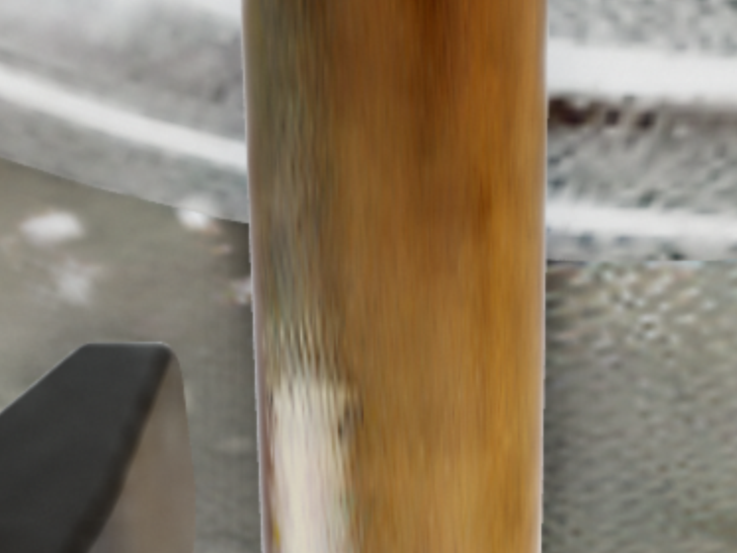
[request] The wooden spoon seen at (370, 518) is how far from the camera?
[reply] 8.6 cm
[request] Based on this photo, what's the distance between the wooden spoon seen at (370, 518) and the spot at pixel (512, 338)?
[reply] 1.1 cm
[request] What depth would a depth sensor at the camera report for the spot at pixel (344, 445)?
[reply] 8.5 cm
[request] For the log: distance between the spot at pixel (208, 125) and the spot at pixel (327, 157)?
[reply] 1.1 cm
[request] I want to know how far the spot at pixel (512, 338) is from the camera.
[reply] 8.3 cm
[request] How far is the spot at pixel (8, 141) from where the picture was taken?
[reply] 9.0 cm
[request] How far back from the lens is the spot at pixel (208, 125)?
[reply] 8.9 cm
